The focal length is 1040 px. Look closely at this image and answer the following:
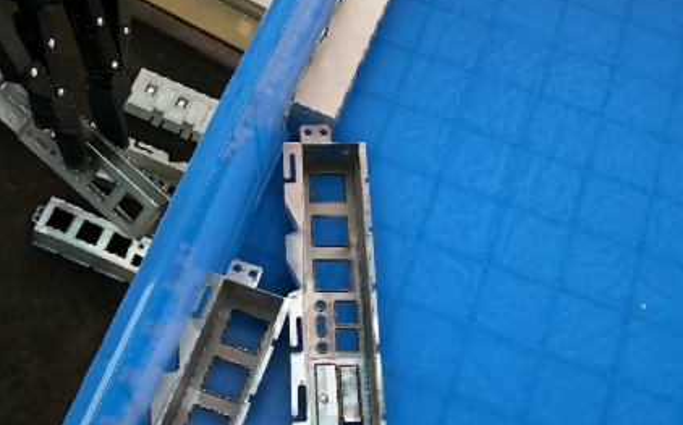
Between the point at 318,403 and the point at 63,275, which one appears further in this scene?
the point at 63,275

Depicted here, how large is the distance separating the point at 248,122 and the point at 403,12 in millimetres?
137

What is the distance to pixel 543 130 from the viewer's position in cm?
47.8

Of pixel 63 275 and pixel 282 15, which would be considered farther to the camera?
pixel 63 275

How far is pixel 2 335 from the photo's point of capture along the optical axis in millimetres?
658

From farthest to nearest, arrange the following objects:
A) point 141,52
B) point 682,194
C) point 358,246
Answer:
point 141,52, point 682,194, point 358,246

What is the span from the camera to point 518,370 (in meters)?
0.42

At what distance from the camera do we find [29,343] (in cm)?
66.0

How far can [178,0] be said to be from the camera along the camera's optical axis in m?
0.78

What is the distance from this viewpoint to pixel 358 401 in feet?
1.34

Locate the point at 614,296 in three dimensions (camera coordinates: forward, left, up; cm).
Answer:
(44.3, -11.7, -3.6)

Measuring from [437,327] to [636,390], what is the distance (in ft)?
0.28

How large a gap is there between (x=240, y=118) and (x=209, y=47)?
0.40 m

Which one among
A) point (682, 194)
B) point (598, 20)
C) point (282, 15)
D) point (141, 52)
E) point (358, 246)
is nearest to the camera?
point (282, 15)

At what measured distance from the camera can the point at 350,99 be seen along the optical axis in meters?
0.47

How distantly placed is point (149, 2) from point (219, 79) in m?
0.08

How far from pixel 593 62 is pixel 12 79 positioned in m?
0.30

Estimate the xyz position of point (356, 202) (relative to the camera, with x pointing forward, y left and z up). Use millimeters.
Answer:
(448, -7, 4)

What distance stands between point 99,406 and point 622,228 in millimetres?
246

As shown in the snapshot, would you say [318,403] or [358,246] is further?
[358,246]

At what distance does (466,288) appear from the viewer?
437 mm

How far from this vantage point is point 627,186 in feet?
1.54

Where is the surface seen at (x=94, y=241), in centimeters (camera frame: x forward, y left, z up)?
(69.7, 16.5, -1.9)
